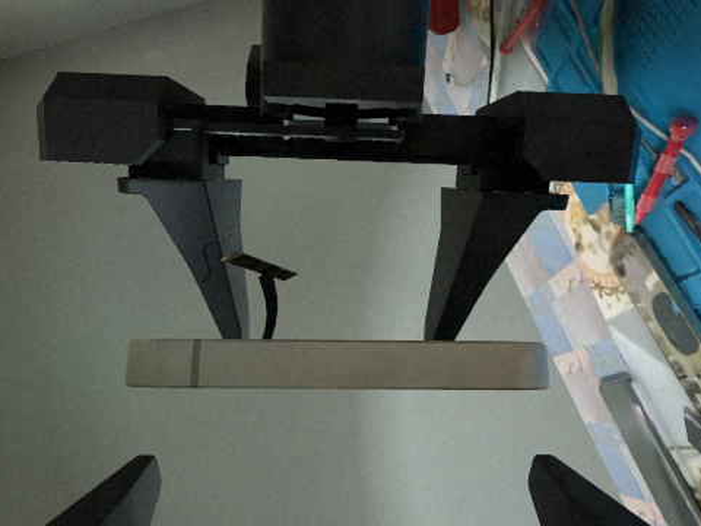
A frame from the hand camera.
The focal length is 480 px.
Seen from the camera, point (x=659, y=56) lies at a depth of 33.3 cm.
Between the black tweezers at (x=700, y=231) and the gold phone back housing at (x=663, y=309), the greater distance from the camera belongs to the gold phone back housing.
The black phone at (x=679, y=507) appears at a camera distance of 46.7 cm.
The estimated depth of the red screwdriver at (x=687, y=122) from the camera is 31.4 cm.
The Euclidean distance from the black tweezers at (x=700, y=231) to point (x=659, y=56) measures 12.4 cm.
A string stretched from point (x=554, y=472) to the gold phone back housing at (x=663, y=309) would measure 37.0 cm.
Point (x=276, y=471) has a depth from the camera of 151.4 cm.
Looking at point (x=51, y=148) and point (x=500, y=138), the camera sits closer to point (x=51, y=148).
